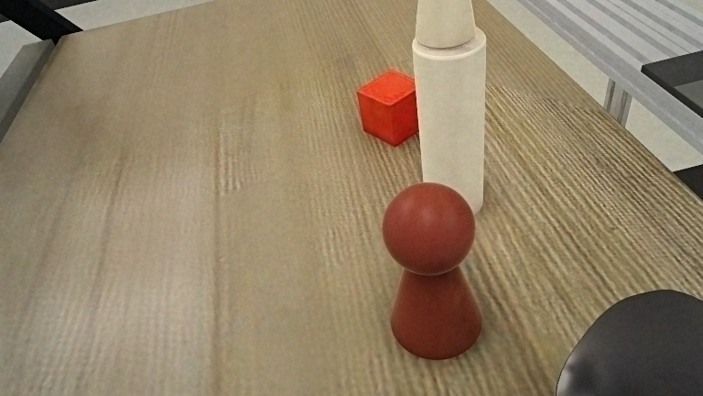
sensor-to-pale cylinder at (437,99) distance (inches) ... 8.3
closest between the red cube at (396,121) and the spot at pixel (534,235) ... spot at pixel (534,235)
dist the pale cylinder at (437,99) to the red cube at (396,121) (inches) ... 3.4
depth of the spot at pixel (87,81) (inches) ... 17.5
the spot at pixel (189,173) to the spot at pixel (534,235) dist (inches) ... 8.1
